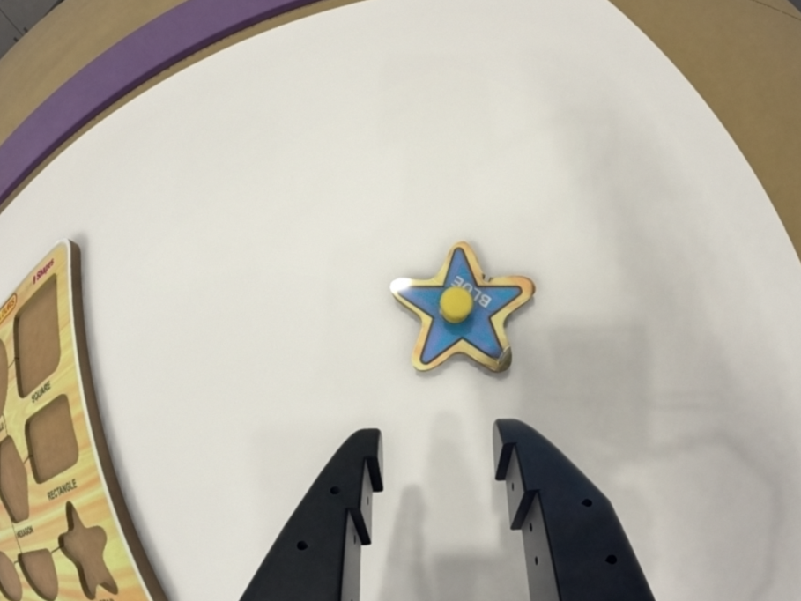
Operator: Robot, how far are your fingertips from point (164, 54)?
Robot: Approximately 314 mm.
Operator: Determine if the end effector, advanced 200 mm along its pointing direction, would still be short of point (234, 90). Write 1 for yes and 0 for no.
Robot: 0
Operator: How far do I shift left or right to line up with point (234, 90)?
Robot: Something like 98 mm left.
